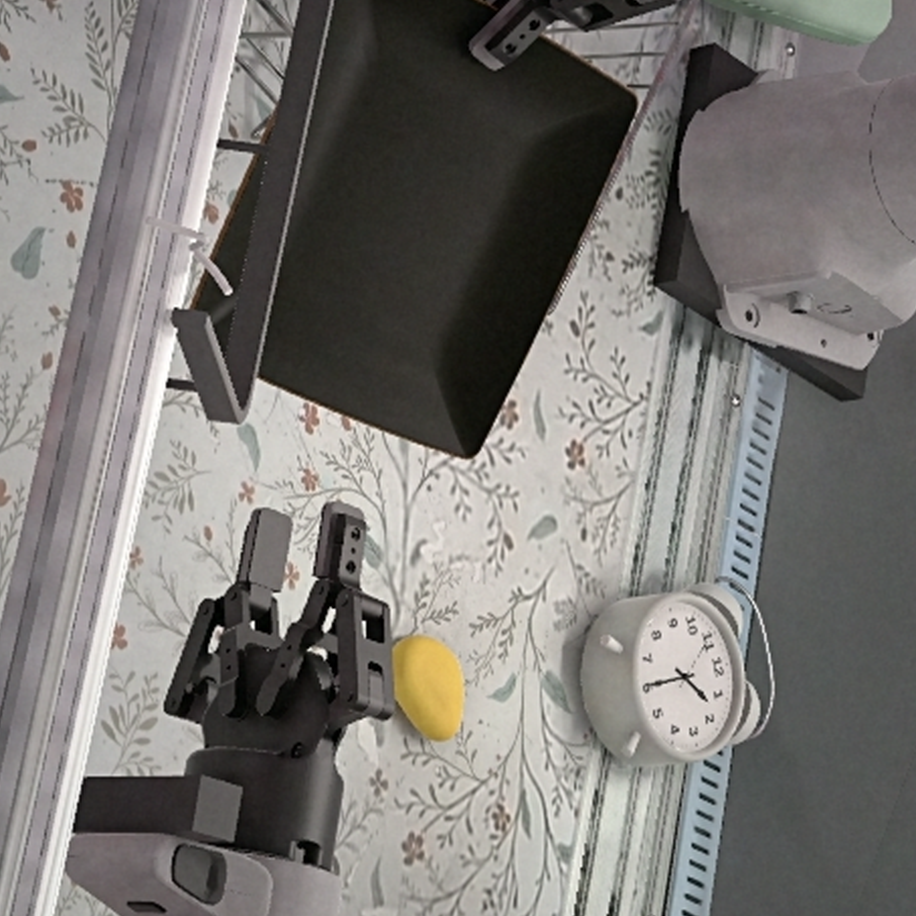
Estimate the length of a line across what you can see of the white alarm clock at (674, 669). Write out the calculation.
Physical size ≈ 10.6 cm
Endpoints: (657, 594), (697, 762)
Size in the image = √((697 − 657)² + (762 − 594)²) = 173 px
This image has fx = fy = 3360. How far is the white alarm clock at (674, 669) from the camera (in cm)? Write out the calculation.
Distance = focal length × physical size ÷ size in the image = 3360 × 10.6 ÷ 173 = 205.9 cm
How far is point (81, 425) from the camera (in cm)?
123.8
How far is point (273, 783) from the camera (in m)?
1.538
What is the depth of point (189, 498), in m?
1.837
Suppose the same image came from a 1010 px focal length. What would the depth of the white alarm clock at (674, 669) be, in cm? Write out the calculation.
Distance = focal length × physical size ÷ size in the image = 1010 × 10.6 ÷ 173 = 61.9 cm
